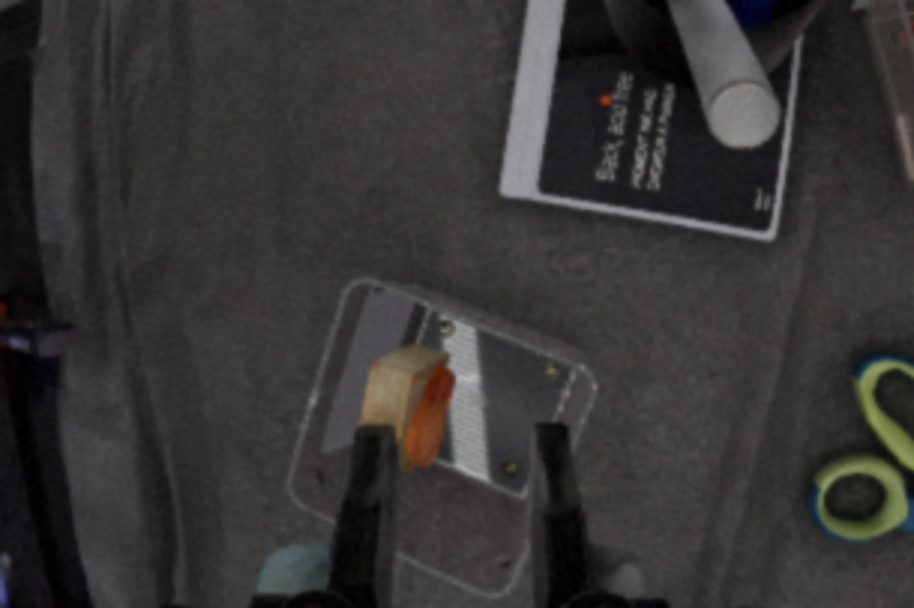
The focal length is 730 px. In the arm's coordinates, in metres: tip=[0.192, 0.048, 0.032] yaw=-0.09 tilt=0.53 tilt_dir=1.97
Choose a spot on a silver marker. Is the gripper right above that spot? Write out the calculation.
Silver marker: at (726, 67)
Going straight down, the gripper lands at: (556, 359)
Offset right in the picture ≈ 0.048 m
Offset up in the picture ≈ 0.077 m
Picture right, in the arm's axes = (cos(yaw), sin(yaw)) = (cos(-0.09), sin(-0.09)) = (0.996, -0.090)
Picture up, in the arm's axes = (-sin(yaw), cos(yaw)) = (0.090, 0.996)
Move = offset right · picture right + offset up · picture up = 0.048 · (0.996, -0.090) + 0.077 · (0.090, 0.996) = (0.055, 0.072) m
New position = tip + move = (0.192, 0.048) + (0.055, 0.072) = (0.247, 0.120) m
Length of the move = √(0.055² + 0.072²) = 0.091 m
Lined up (within 0.02 m)? 0.091 ≥ 0.02, so no
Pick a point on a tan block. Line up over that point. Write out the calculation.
Tan block: at (415, 396)
Going straight down, the gripper lands at: (556, 359)
Offset right in the picture ≈ -0.063 m
Offset up in the picture ≈ -0.024 m
Picture right, in the arm's axes = (cos(yaw), sin(yaw)) = (cos(-0.09), sin(-0.09)) = (0.996, -0.090)
Picture up, in the arm's axes = (-sin(yaw), cos(yaw)) = (0.090, 0.996)
Move = offset right · picture right + offset up · picture up = -0.063 · (0.996, -0.090) + (-0.024) · (0.090, 0.996) = (-0.065, -0.018) m
New position = tip + move = (0.192, 0.048) + (-0.065, -0.018) = (0.127, 0.030) m
Length of the move = √((-0.065)² + (-0.018)²) = 0.067 m
Lined up to begin with (within 0.02 m)? 0.067 ≥ 0.02, so no
